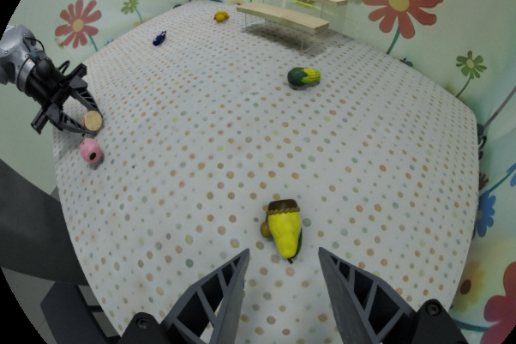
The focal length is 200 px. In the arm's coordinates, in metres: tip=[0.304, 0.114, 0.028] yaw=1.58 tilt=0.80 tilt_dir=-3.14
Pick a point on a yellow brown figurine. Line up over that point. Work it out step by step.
Yellow brown figurine: at (278, 222)
Going straight down, the gripper lands at: (280, 259)
Error right in the image ≈ -0.003 m
Error up in the image ≈ 0.028 m
Image right, in the arm's axes = (cos(yaw), sin(yaw)) = (cos(1.58), sin(1.58)) = (-0.009, 1.000)
Image up, in the arm's axes = (-sin(yaw), cos(yaw)) = (-1.000, -0.009)
Move = error right × image right + error up × image up = -0.003 × (-0.009, 1.000) + 0.028 × (-1.000, -0.009) = (-0.028, -0.003) m
Target = tip + move = (0.304, 0.114) + (-0.028, -0.003) = (0.276, 0.111) m
Distance to move = √((-0.028)² + (-0.003)²) = 0.028 m
Lined up before moving (within 0.02 m)? 0.028 ≥ 0.02, so no
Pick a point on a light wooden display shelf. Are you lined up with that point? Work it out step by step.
Light wooden display shelf: at (275, 12)
Going straight down, the gripper lands at: (280, 259)
Error right in the image ≈ -0.002 m
Error up in the image ≈ 0.393 m
Image right, in the arm's axes = (cos(yaw), sin(yaw)) = (cos(1.58), sin(1.58)) = (-0.009, 1.000)
Image up, in the arm's axes = (-sin(yaw), cos(yaw)) = (-1.000, -0.009)
Move = error right × image right + error up × image up = -0.002 × (-0.009, 1.000) + 0.393 × (-1.000, -0.009) = (-0.393, -0.006) m
Target = tip + move = (0.304, 0.114) + (-0.393, -0.006) = (-0.089, 0.108) m
Distance to move = √((-0.393)² + (-0.006)²) = 0.393 m
Lined up (within 0.02 m)? 0.393 ≥ 0.02, so no
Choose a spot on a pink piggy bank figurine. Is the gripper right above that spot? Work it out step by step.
Pink piggy bank figurine: at (92, 152)
Going straight down, the gripper lands at: (280, 259)
Error right in the image ≈ -0.248 m
Error up in the image ≈ 0.098 m
Image right, in the arm's axes = (cos(yaw), sin(yaw)) = (cos(1.58), sin(1.58)) = (-0.009, 1.000)
Image up, in the arm's axes = (-sin(yaw), cos(yaw)) = (-1.000, -0.009)
Move = error right × image right + error up × image up = -0.248 × (-0.009, 1.000) + 0.098 × (-1.000, -0.009) = (-0.096, -0.249) m
Target = tip + move = (0.304, 0.114) + (-0.096, -0.249) = (0.208, -0.135) m
Distance to move = √((-0.096)² + (-0.249)²) = 0.267 m
Lined up (within 0.02 m)? 0.267 ≥ 0.02, so no
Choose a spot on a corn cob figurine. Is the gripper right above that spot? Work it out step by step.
Corn cob figurine: at (303, 78)
Going straight down, the gripper lands at: (280, 259)
Error right in the image ≈ 0.034 m
Error up in the image ≈ 0.221 m
Image right, in the arm's axes = (cos(yaw), sin(yaw)) = (cos(1.58), sin(1.58)) = (-0.009, 1.000)
Image up, in the arm's axes = (-sin(yaw), cos(yaw)) = (-1.000, -0.009)
Move = error right × image right + error up × image up = 0.034 × (-0.009, 1.000) + 0.221 × (-1.000, -0.009) = (-0.221, 0.032) m
Target = tip + move = (0.304, 0.114) + (-0.221, 0.032) = (0.083, 0.146) m
Distance to move = √((-0.221)² + 0.032²) = 0.223 m
Lined up (within 0.02 m)? 0.223 ≥ 0.02, so no
